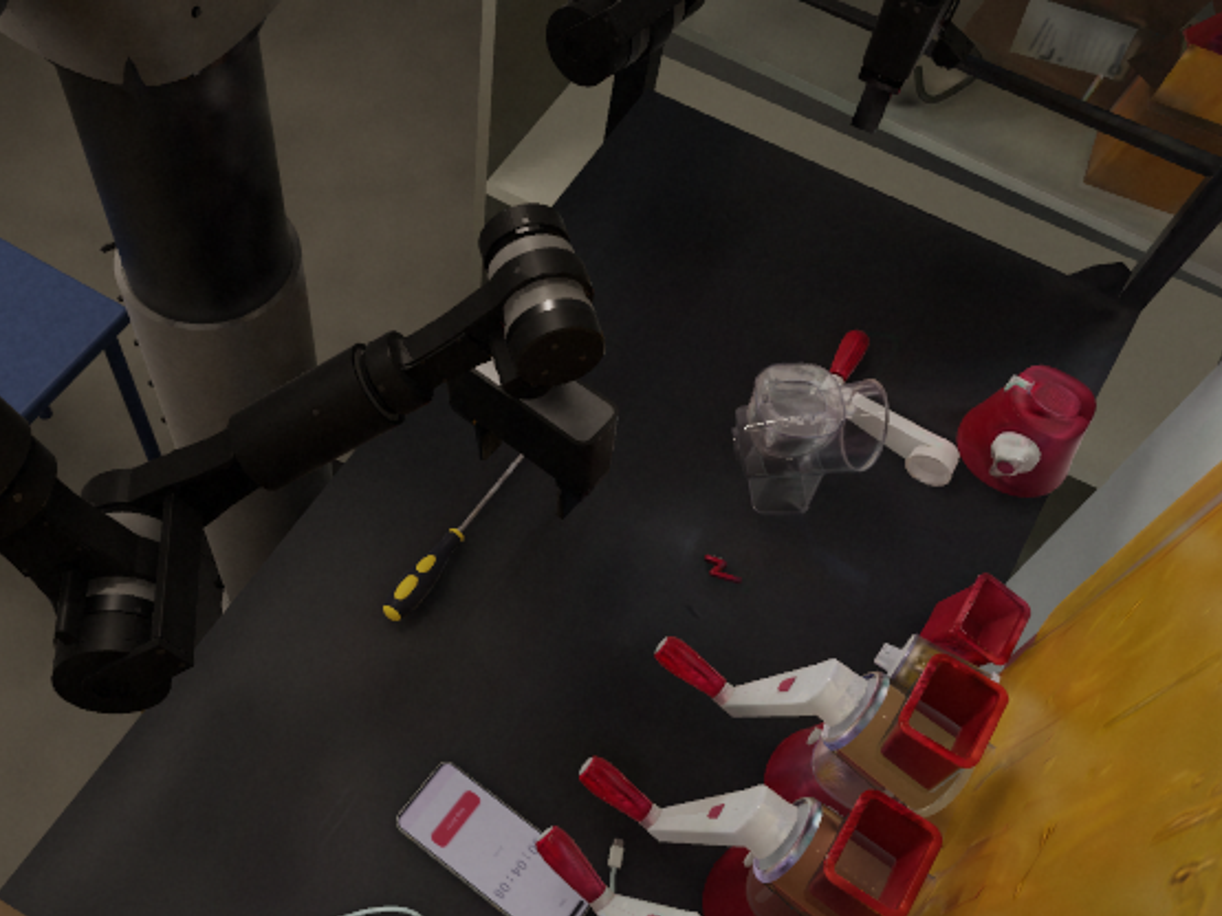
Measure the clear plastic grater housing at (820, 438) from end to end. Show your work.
Actual size ≈ 13.2 cm
Edges: (733, 438), (887, 438)
Size in the image = 887 - 733 = 154 px
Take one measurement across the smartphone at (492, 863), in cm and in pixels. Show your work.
Actual size ≈ 7.0 cm
Edges: (473, 889), (527, 821)
Size in the image = √((527 - 473)² + (889 - 821)²) = 87 px
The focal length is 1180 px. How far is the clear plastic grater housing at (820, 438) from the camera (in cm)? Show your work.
Depth = focal length × actual size / size in the image = 1180 × 13.2 / 154 = 101.1 cm
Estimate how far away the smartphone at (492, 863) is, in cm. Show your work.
Depth = focal length × actual size / size in the image = 1180 × 7.0 / 87 = 94.9 cm
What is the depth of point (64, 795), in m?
1.714
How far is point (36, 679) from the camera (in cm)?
179.8
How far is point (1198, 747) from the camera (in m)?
0.561
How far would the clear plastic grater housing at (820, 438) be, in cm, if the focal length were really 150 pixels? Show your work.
Depth = focal length × actual size / size in the image = 150 × 13.2 / 154 = 12.9 cm
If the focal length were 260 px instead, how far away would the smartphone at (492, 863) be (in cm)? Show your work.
Depth = focal length × actual size / size in the image = 260 × 7.0 / 87 = 20.9 cm
